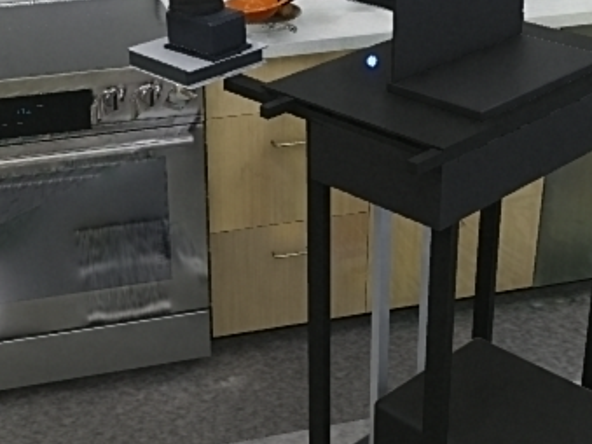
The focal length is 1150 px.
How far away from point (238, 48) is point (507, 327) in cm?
147.5

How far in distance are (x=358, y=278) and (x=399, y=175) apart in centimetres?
130.0

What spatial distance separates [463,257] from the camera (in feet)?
10.403

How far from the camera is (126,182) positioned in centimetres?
269.3

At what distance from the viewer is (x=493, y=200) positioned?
6.165 ft

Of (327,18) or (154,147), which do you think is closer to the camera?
(154,147)

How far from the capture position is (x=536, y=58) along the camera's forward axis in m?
2.024

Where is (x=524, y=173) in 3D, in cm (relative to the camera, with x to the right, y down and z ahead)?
(37.9, -8.0, 192.3)

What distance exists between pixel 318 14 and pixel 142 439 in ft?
3.734

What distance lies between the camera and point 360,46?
2766 millimetres

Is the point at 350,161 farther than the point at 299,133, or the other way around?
the point at 299,133

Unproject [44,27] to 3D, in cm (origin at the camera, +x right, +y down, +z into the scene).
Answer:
(-62.2, -48.2, 280.0)

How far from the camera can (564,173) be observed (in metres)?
3.138

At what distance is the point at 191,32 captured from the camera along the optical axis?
2.037 meters

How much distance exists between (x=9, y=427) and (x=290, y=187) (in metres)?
0.914

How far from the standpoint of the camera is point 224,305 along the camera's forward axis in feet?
9.873
